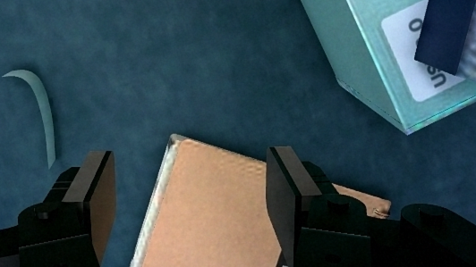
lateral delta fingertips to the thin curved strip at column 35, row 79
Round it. 10 cm left
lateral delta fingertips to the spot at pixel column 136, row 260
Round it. 3 cm left
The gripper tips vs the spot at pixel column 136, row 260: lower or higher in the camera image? higher
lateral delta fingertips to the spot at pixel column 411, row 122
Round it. 10 cm right
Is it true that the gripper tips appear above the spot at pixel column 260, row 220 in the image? yes
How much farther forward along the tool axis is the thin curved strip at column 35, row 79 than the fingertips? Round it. 17 cm
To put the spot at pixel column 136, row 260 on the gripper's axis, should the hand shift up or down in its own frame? down
